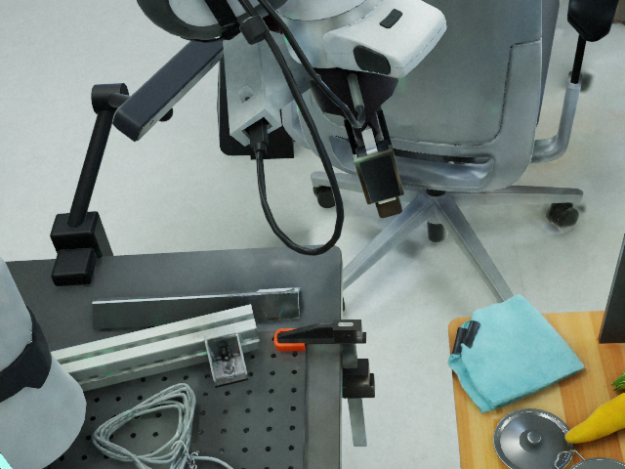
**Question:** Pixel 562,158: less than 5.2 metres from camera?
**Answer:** yes

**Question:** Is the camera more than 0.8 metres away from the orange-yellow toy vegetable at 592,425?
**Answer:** yes

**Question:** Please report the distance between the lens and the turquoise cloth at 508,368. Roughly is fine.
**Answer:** 1.2 metres

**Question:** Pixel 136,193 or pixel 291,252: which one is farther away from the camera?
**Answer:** pixel 136,193

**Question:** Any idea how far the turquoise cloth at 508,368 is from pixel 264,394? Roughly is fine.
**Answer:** 0.4 metres

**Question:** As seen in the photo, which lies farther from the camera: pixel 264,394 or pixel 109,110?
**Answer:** pixel 109,110

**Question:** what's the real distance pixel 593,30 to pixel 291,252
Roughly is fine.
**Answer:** 0.6 metres

